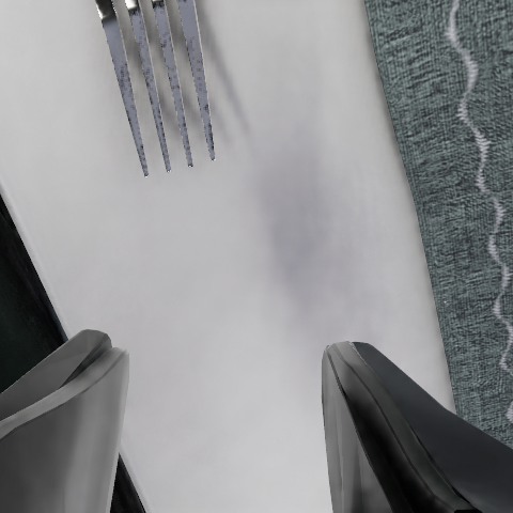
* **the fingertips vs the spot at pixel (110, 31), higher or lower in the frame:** lower
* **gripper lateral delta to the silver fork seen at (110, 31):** left by 3.1 cm
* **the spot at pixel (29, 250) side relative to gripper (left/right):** left
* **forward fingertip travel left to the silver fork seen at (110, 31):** 10.5 cm
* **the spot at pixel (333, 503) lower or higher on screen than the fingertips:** lower
